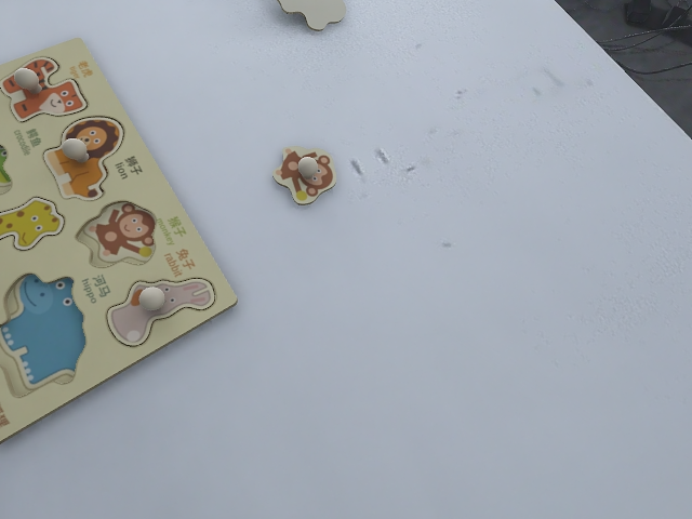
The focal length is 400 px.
Query: Depth-wise, point 204,24 or the animal puzzle board at pixel 125,239: which comes first?
(a) point 204,24 (b) the animal puzzle board at pixel 125,239
Result: (b)
Query: what is distance between point 164,64 and the animal puzzle board at pixel 125,239
(a) 5.3 centimeters (b) 8.5 centimeters (c) 13.5 centimeters
Result: (c)
Query: Give the 3D distance separating point 608,201 and point 655,220.
(a) 5.9 centimeters (b) 1.2 centimeters (c) 2.1 centimeters (d) 3.5 centimeters
Result: (d)
